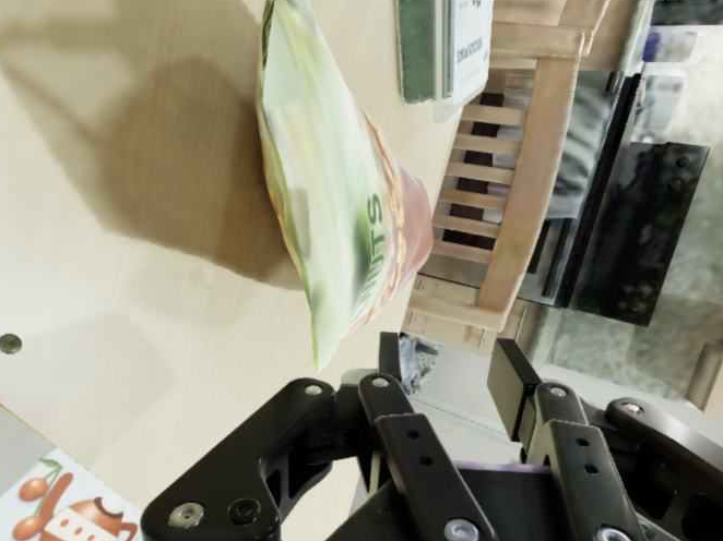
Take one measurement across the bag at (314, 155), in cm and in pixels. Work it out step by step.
Physical size ≈ 8.4 cm
Edges: (263, 169), (384, 137)
Size in pixels = sqrt((384 - 263)^2 + (169 - 137)^2) = 125 px
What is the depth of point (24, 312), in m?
0.211
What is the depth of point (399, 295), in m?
0.587
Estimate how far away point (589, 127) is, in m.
1.359
